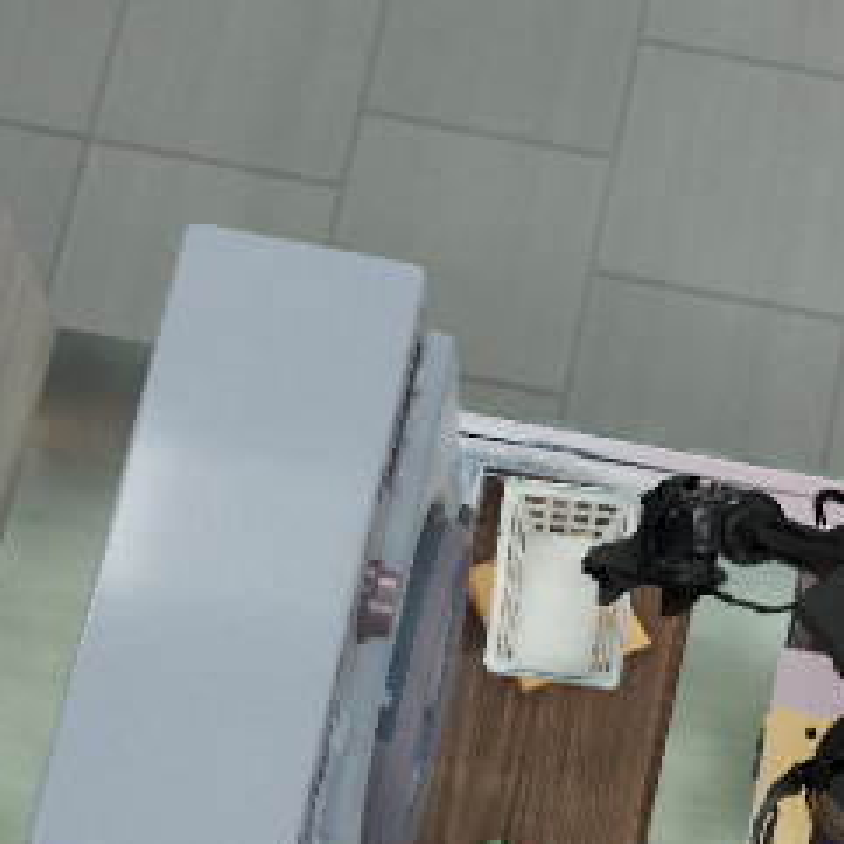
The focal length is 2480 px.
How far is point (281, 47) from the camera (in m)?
2.945
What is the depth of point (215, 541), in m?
1.378
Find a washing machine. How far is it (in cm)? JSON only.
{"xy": [222, 632], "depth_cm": 136.5}
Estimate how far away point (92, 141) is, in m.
2.907
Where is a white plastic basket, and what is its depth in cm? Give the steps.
Pixel: (551, 646)
Opposite edges: (551, 678), (573, 487)
Span in the image = √((573 − 551)² + (678 − 487)²) = 192 px
Physical span ≈ 14.4 cm
Distance = focal length × physical span / span in the image = 2480 × 14.4 / 192 = 186.0 cm
